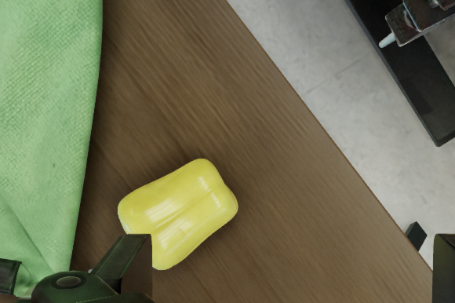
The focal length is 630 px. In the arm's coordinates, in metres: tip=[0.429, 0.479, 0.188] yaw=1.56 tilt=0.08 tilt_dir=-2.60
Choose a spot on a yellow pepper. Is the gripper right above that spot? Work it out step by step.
Yellow pepper: pixel (158, 208)
Where the gripper would land: (281, 185)
Gap right in the image ~ -0.062 m
Gap up in the image ~ -0.007 m
Image right, in the arm's axes = (cos(yaw), sin(yaw)) = (cos(1.56), sin(1.56)) = (0.011, 1.000)
Image up, in the arm's axes = (-sin(yaw), cos(yaw)) = (-1.000, 0.011)
Move = gap right * image right + gap up * image up = -0.062 * (0.011, 1.000) + (-0.007) * (-1.000, 0.011) = (0.006, -0.062) m
New position = tip + move = (0.429, 0.479) + (0.006, -0.062) = (0.435, 0.417) m
Length of the move = sqrt(0.006**2 + (-0.062)**2) = 0.062 m
Lined up (within 0.02 m)? 0.062 >= 0.02, so no
